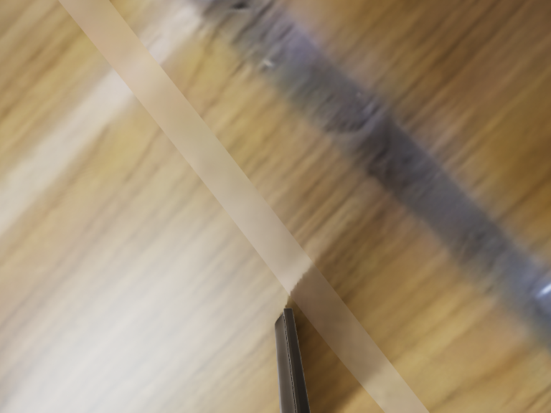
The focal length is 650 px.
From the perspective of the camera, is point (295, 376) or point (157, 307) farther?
point (157, 307)

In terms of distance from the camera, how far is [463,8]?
0.734ft

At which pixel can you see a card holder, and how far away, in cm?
[290, 402], 16.8 cm

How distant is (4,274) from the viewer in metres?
0.234

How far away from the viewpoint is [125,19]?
0.726ft

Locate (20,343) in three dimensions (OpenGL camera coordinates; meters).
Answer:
(-0.094, -0.051, -0.238)

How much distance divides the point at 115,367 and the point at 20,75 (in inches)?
4.35

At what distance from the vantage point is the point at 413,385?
0.245 m

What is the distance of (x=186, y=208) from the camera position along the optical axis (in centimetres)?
23.2

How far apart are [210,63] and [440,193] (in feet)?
0.310

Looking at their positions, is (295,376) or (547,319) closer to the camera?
(295,376)

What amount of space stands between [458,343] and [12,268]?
167 mm

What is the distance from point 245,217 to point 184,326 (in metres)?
0.047

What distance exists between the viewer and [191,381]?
24.2 centimetres

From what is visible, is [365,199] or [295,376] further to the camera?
[365,199]

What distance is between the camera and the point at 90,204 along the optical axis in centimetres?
23.1

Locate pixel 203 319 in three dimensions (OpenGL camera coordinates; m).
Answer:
(-0.027, -0.042, -0.239)

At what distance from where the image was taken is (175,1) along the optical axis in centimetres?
22.1
